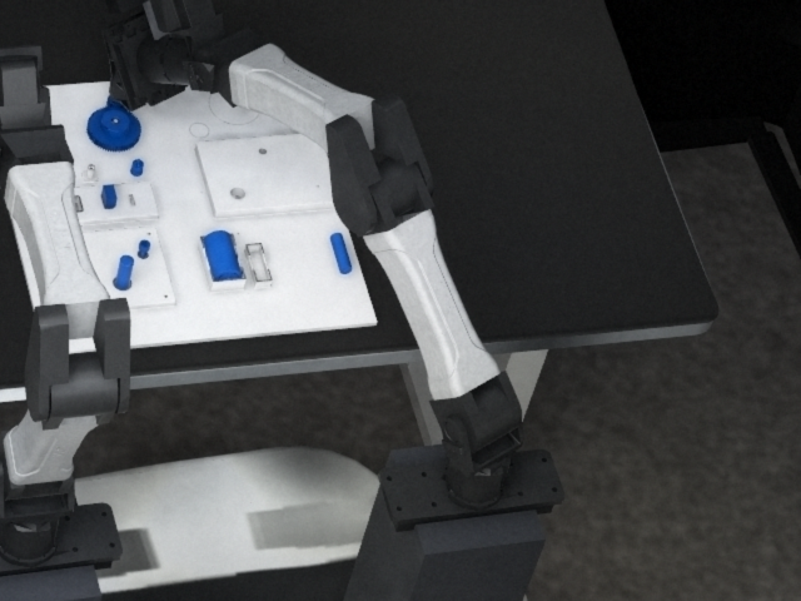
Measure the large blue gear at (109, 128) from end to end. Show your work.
Actual size ≈ 6.2 cm
Edges: (87, 126), (141, 132)
Size in pixels = √((141 − 87)² + (132 − 126)²) = 54 px
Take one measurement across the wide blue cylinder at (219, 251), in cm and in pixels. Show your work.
Actual size ≈ 5.9 cm
Edges: (214, 231), (228, 279)
Size in pixels = √((228 − 214)² + (279 − 231)²) = 50 px
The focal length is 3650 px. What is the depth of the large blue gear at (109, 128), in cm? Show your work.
Distance from the camera = focal length × actual size ÷ size in pixels = 3650 × 6.2 ÷ 54 = 419.1 cm
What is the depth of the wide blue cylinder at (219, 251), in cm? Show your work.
Distance from the camera = focal length × actual size ÷ size in pixels = 3650 × 5.9 ÷ 50 = 430.7 cm
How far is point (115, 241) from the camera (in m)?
4.120
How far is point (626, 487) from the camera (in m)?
5.021
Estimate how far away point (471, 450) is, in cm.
389.9
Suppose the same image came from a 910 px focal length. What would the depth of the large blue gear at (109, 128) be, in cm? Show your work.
Distance from the camera = focal length × actual size ÷ size in pixels = 910 × 6.2 ÷ 54 = 104.5 cm
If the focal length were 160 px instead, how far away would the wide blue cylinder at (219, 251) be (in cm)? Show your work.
Distance from the camera = focal length × actual size ÷ size in pixels = 160 × 5.9 ÷ 50 = 18.9 cm
